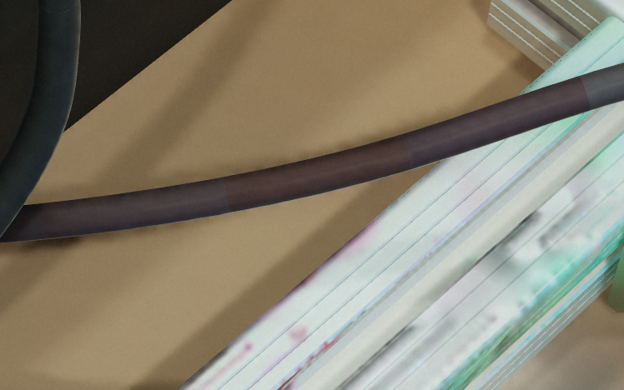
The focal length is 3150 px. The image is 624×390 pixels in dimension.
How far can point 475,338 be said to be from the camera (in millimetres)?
632

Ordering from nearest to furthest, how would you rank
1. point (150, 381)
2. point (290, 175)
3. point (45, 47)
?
point (45, 47)
point (290, 175)
point (150, 381)

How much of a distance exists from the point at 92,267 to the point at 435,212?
7.9cm

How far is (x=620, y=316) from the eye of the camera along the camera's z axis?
679mm

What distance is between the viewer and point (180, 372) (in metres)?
0.665

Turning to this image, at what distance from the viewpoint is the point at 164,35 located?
69.8 centimetres

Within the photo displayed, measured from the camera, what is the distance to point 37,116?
0.587 m

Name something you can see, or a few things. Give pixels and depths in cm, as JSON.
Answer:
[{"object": "cord", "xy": [505, 114], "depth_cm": 61.3}]

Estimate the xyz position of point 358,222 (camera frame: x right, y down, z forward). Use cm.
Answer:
(1.0, 0.6, 68.7)

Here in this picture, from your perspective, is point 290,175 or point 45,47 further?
point 290,175

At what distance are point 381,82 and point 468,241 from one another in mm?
63

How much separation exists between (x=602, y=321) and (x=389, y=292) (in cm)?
6.2

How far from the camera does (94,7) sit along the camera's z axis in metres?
0.652

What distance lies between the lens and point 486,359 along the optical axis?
63.8 cm

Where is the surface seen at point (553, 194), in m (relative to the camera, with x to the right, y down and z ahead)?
(0.050, 0.000, 0.652)

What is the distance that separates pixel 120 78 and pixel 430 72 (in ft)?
0.231

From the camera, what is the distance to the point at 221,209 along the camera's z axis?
611 mm

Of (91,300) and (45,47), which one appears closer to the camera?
(45,47)
